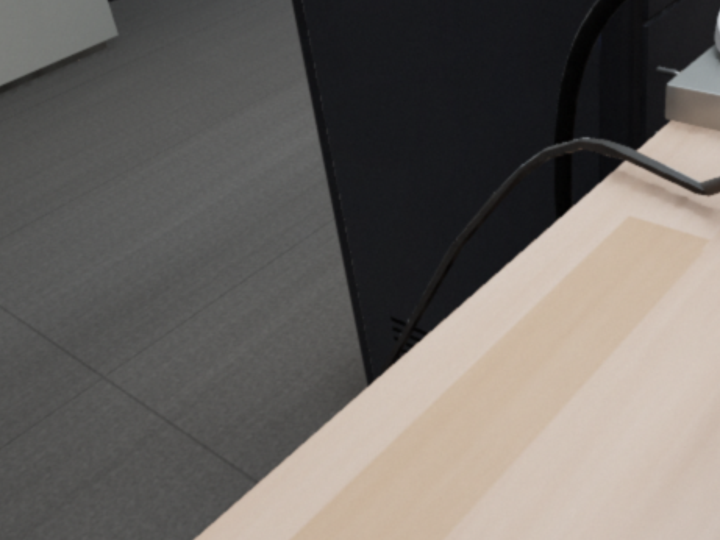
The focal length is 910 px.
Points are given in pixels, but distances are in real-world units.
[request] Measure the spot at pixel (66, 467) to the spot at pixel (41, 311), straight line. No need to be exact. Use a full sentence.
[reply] The direct distance between the spot at pixel (66, 467) and the spot at pixel (41, 311) works out to 0.4 metres.
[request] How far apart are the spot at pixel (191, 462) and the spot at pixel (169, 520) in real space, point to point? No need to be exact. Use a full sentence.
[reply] A string stretched from the spot at pixel (191, 462) to the spot at pixel (169, 520) would measure 0.1 metres.
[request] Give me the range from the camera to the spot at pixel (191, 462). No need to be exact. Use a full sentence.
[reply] The spot at pixel (191, 462) sits 1.4 metres from the camera.
